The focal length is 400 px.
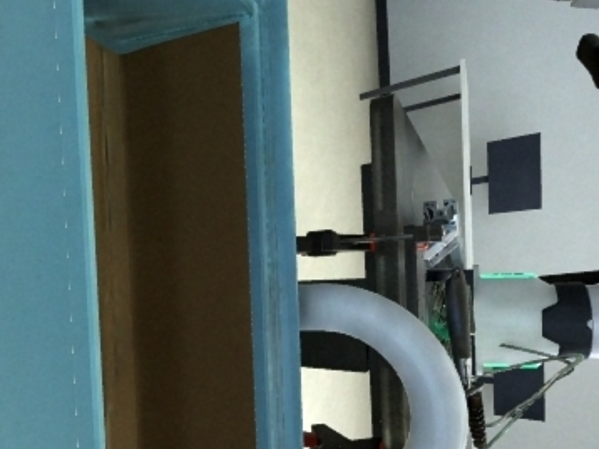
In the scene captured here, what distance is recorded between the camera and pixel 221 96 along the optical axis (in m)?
0.16

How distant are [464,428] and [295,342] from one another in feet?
0.21

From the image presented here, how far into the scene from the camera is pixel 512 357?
0.70 meters

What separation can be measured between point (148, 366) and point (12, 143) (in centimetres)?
9.9

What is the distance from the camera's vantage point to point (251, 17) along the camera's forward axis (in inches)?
6.37

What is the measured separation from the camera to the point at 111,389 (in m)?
0.13

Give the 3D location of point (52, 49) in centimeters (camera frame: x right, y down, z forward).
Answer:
(-4.9, -3.4, 7.7)

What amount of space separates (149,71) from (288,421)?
146 millimetres

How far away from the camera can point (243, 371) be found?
0.479 ft

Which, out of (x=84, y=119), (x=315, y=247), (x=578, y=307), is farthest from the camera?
(x=578, y=307)

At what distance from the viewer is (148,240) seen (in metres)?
0.15

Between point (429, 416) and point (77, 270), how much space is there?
0.13 m

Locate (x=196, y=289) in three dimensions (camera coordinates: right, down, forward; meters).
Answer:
(-0.040, 0.025, 0.150)

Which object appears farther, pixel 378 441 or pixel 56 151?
pixel 378 441

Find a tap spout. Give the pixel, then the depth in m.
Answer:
[328,307], 0.161 m

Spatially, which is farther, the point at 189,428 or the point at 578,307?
the point at 578,307

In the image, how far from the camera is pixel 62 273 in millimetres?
72

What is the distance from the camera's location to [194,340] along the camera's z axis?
0.484ft
